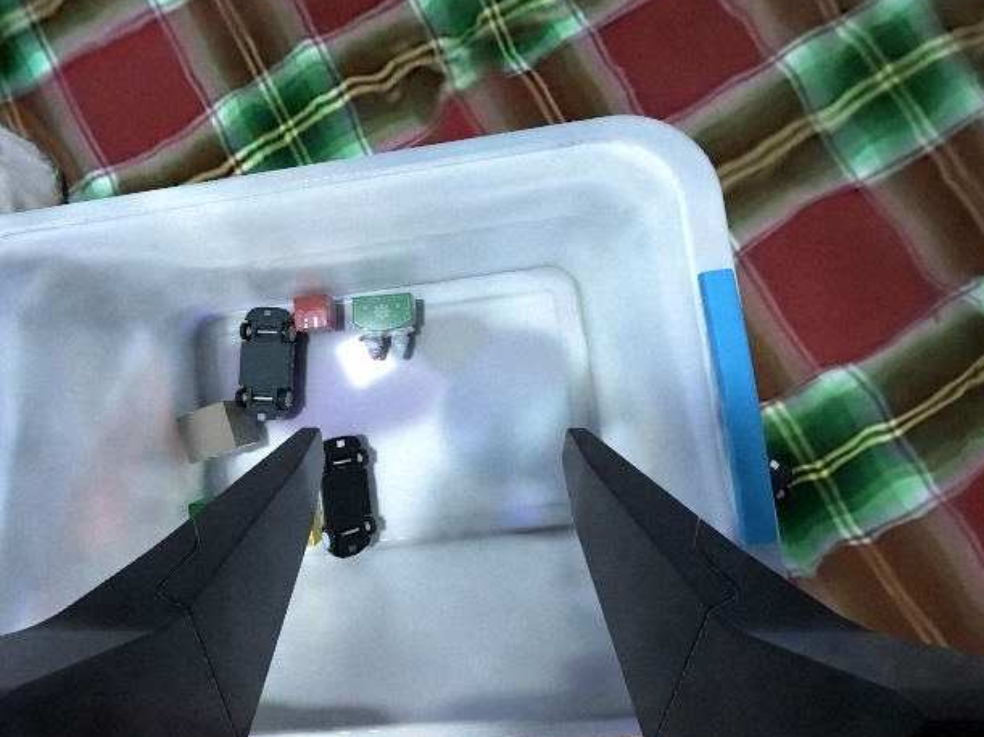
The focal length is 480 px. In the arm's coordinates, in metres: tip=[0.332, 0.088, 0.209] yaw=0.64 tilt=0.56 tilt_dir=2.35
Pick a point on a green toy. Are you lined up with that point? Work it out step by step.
Green toy: at (369, 314)
Going straight down, the gripper lands at: (464, 407)
Offset right in the picture ≈ -0.049 m
Offset up in the picture ≈ 0.050 m
Picture right, in the arm's axes = (cos(yaw), sin(yaw)) = (cos(0.64), sin(0.64)) = (0.802, 0.597)
Picture up, in the arm's axes = (-sin(yaw), cos(yaw)) = (-0.597, 0.802)
Move = offset right × picture right + offset up × picture up = -0.049 × (0.802, 0.597) + 0.050 × (-0.597, 0.802) = (-0.069, 0.011) m
Target = tip + move = (0.332, 0.088) + (-0.069, 0.011) = (0.263, 0.099) m
Length of the move = √((-0.069)² + 0.011²) = 0.070 m
Lined up (within 0.02 m)? 0.070 ≥ 0.02, so no
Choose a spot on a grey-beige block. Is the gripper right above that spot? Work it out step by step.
Grey-beige block: at (224, 432)
Going straight down, the gripper lands at: (464, 407)
Offset right in the picture ≈ -0.121 m
Offset up in the picture ≈ -0.011 m
Picture right, in the arm's axes = (cos(yaw), sin(yaw)) = (cos(0.64), sin(0.64)) = (0.802, 0.597)
Picture up, in the arm's axes = (-sin(yaw), cos(yaw)) = (-0.597, 0.802)
Move = offset right × picture right + offset up × picture up = -0.121 × (0.802, 0.597) + (-0.011) × (-0.597, 0.802) = (-0.090, -0.081) m
Target = tip + move = (0.332, 0.088) + (-0.090, -0.081) = (0.242, 0.007) m
Length of the move = √((-0.090)² + (-0.081)²) = 0.121 m
Lined up (within 0.02 m)? 0.121 ≥ 0.02, so no
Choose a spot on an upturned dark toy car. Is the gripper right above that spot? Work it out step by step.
Upturned dark toy car: at (277, 325)
Going straight down, the gripper lands at: (464, 407)
Offset right in the picture ≈ -0.099 m
Offset up in the picture ≈ 0.045 m
Picture right, in the arm's axes = (cos(yaw), sin(yaw)) = (cos(0.64), sin(0.64)) = (0.802, 0.597)
Picture up, in the arm's axes = (-sin(yaw), cos(yaw)) = (-0.597, 0.802)
Move = offset right × picture right + offset up × picture up = -0.099 × (0.802, 0.597) + 0.045 × (-0.597, 0.802) = (-0.106, -0.023) m
Target = tip + move = (0.332, 0.088) + (-0.106, -0.023) = (0.226, 0.065) m
Length of the move = √((-0.106)² + (-0.023)²) = 0.108 m
Lined up (within 0.02 m)? 0.108 ≥ 0.02, so no
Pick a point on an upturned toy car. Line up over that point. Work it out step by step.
Upturned toy car: at (351, 481)
Going straight down, the gripper lands at: (464, 407)
Offset right in the picture ≈ -0.057 m
Offset up in the picture ≈ -0.037 m
Picture right, in the arm's axes = (cos(yaw), sin(yaw)) = (cos(0.64), sin(0.64)) = (0.802, 0.597)
Picture up, in the arm's axes = (-sin(yaw), cos(yaw)) = (-0.597, 0.802)
Move = offset right × picture right + offset up × picture up = -0.057 × (0.802, 0.597) + (-0.037) × (-0.597, 0.802) = (-0.024, -0.064) m
Target = tip + move = (0.332, 0.088) + (-0.024, -0.064) = (0.308, 0.024) m
Length of the move = √((-0.024)² + (-0.064)²) = 0.068 m
Lined up before the move (within 0.02 m)? 0.068 ≥ 0.02, so no
